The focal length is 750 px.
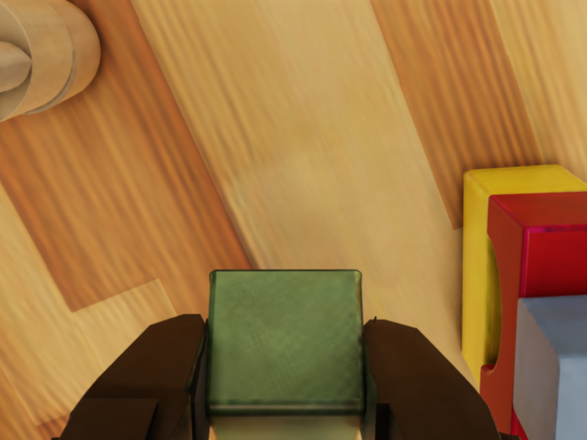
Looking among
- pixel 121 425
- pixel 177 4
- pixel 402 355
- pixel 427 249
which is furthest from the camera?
pixel 427 249

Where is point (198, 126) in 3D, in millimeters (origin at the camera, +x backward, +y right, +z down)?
(-220, -28, -27)

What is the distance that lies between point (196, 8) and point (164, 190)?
0.054 meters

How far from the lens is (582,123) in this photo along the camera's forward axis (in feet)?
0.728

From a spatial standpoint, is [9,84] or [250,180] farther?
[250,180]

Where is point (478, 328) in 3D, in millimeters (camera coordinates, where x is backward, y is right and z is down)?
(-217, 53, 31)

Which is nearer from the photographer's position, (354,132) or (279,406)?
(279,406)

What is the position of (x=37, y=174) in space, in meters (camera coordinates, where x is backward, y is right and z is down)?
(-0.224, -0.076, -0.013)

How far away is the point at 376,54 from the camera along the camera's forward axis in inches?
8.46

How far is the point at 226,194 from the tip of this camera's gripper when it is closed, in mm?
84

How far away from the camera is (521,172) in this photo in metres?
0.218

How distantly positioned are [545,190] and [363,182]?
0.052m

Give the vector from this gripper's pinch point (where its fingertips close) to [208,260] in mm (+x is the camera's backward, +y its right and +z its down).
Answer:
(-79, -25, -18)

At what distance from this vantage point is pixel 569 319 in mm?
160

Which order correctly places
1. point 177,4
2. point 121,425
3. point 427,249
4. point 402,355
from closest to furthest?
point 121,425 < point 402,355 < point 177,4 < point 427,249

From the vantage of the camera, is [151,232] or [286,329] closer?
[286,329]

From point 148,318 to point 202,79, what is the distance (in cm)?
7.7

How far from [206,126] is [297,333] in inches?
3.72

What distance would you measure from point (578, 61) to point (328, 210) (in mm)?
83

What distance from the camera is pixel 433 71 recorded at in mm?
217

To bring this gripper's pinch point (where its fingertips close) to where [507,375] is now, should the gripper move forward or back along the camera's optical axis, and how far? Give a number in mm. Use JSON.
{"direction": "forward", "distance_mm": 32}

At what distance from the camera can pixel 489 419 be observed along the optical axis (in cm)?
11.3

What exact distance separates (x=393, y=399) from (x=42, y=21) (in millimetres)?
113

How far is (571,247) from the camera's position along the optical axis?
170 millimetres

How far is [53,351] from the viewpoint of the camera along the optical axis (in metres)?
0.241

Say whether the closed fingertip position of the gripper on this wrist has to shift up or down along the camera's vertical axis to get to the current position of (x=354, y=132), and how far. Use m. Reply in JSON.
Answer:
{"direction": "up", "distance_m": 0.056}

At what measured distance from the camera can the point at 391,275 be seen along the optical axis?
0.772 ft
